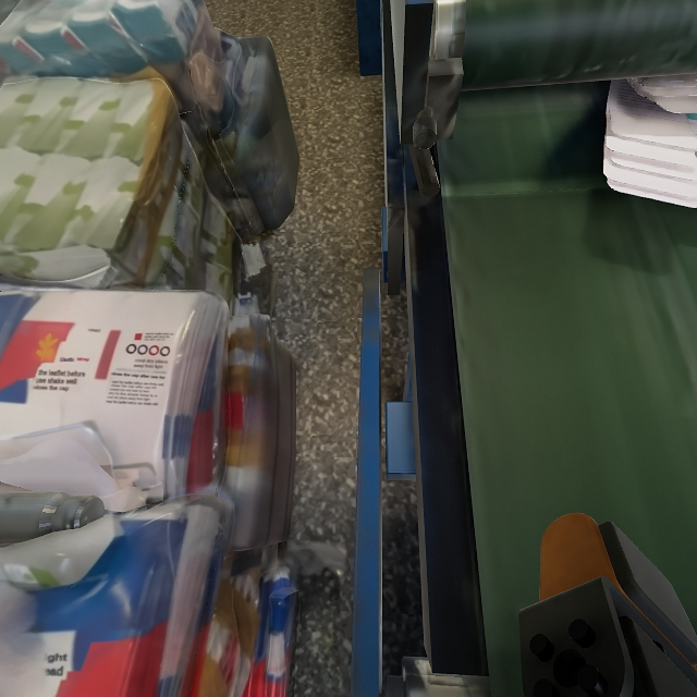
How far away from the viewer does the red blue wrapped pack at (155, 417) sit?
1) 329 mm
2) 527 mm
Answer: 2)
camera to the grey bottle at (34, 511) distance pls
1) 461 mm
2) 2159 mm
3) 997 mm
Answer: 1)
Pixel (296, 39) is how far from the grey bottle at (34, 511)?
1) 1807 mm
2) 1122 mm
3) 697 mm
Answer: 1)
What distance is pixel (520, 672) from the camera at?
1) 651 mm
2) 329 mm
3) 1289 mm
4) 166 mm
Answer: 4)
Give me the depth of pixel (296, 39).
1) 7207 mm
2) 3355 mm
3) 1562 mm
Answer: 3)
Checking: how far is pixel (17, 429) from my camera right now?
1) 263 mm
2) 527 mm
3) 746 mm
4) 372 mm
Answer: 2)
In this picture, how far from the camera is pixel (510, 607)?
1) 452 mm
2) 281 mm
3) 109 mm
4) 175 mm
Answer: 4)
Does pixel (266, 225) or pixel (56, 499) sit farther from the camera?
1) pixel (56, 499)
2) pixel (266, 225)
Answer: 2)
